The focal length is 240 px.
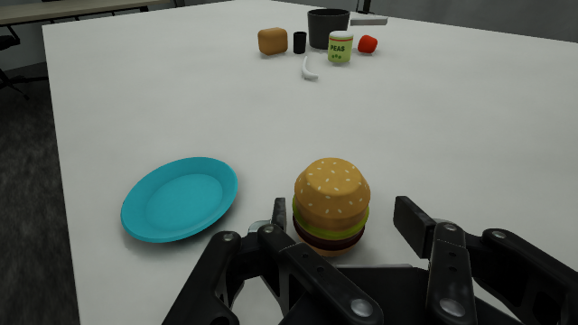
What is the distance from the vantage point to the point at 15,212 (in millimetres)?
1257

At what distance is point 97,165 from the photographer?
25.9cm

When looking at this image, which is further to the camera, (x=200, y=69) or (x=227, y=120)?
(x=200, y=69)

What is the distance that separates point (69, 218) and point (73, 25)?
3.421ft

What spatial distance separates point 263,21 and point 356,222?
86.7cm

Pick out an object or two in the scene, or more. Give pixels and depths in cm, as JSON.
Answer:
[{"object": "green can", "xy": [340, 52], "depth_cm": 46.3}, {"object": "toy loaf", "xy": [279, 41], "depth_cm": 51.6}, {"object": "toy burger", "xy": [324, 213], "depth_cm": 14.1}, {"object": "blue dish", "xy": [152, 216], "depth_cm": 20.1}, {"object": "black cup", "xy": [299, 39], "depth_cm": 51.0}]

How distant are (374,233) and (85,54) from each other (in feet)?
2.48

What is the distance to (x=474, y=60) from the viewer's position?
18.46 inches

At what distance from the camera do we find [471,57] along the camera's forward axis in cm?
48.5

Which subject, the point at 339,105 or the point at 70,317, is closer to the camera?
the point at 339,105

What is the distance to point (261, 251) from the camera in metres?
0.11

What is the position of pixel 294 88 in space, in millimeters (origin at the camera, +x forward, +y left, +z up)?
(395, -10, 121)

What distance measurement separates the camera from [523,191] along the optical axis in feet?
0.70

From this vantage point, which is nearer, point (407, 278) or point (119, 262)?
point (407, 278)

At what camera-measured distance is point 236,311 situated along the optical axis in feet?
0.49

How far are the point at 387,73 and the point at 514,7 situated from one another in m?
1.14

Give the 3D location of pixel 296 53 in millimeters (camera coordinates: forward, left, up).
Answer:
(532, -17, 241)

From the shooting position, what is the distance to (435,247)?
93mm
